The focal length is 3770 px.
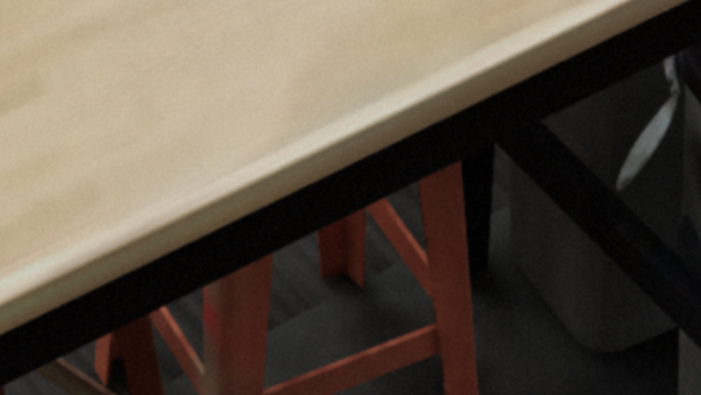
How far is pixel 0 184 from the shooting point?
3.020 meters

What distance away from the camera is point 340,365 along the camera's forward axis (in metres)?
3.911

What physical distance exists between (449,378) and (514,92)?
85.8 cm

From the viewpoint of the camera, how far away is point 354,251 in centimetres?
425.9

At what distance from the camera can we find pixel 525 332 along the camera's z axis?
425.5 cm

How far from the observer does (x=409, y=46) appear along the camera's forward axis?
10.291 ft

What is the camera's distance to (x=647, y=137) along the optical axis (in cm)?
379.5

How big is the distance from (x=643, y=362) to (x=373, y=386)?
0.305m

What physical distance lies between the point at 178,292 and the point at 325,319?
3.894 ft

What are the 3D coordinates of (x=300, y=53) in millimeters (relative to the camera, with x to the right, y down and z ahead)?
(-41, -120, 3129)

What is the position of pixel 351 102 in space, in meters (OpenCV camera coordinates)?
(0.001, -0.078, 3.091)

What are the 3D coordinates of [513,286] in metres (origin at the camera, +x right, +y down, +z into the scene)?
(0.186, 0.101, 4.303)

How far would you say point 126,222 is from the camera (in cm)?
299.3

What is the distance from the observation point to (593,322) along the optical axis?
4204 millimetres

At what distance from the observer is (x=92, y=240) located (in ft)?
9.776

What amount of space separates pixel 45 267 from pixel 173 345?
1007mm
